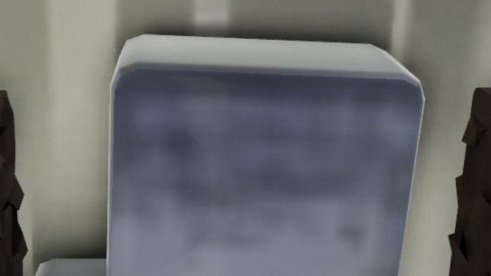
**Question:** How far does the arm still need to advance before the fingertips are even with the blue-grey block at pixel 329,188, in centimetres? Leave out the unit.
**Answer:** 0.6

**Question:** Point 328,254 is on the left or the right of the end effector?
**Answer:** right

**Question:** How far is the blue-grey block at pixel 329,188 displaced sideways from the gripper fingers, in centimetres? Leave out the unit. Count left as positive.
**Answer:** -1.0

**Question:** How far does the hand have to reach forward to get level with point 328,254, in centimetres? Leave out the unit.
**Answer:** 0.6

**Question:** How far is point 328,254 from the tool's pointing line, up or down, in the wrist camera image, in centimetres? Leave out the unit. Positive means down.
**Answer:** 0.8

